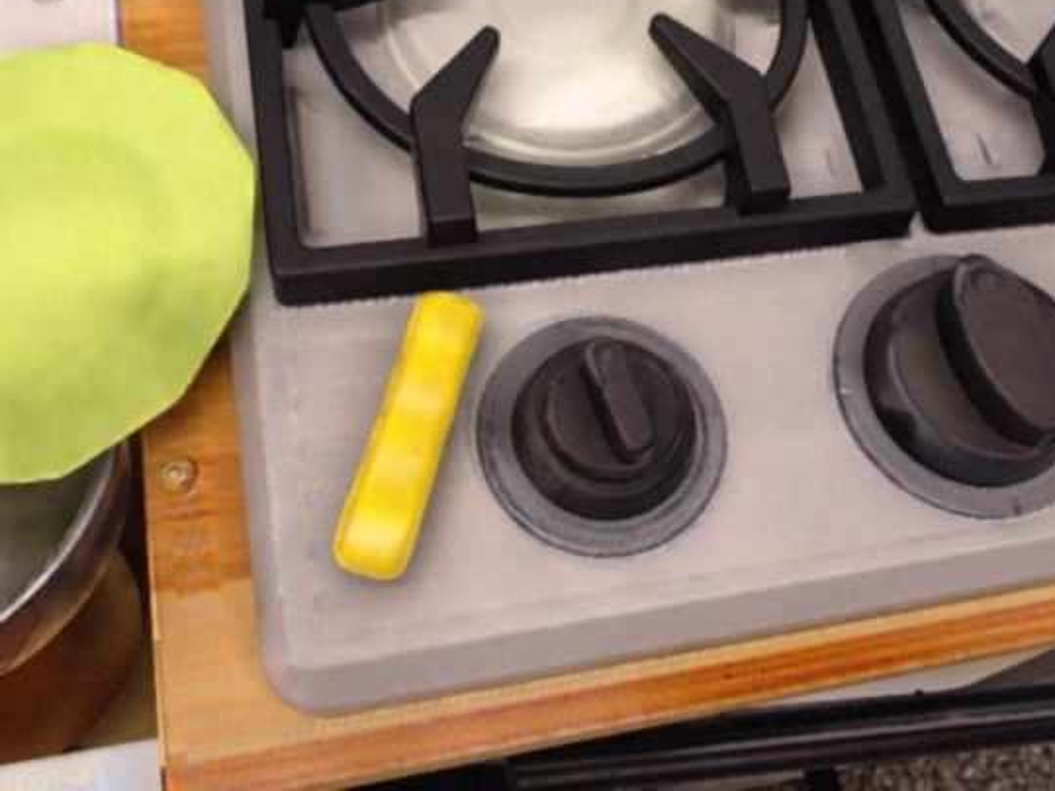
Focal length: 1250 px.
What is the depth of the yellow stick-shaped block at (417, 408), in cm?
23.4
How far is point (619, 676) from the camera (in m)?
0.238
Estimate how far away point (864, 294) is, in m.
0.267
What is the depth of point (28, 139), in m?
0.267
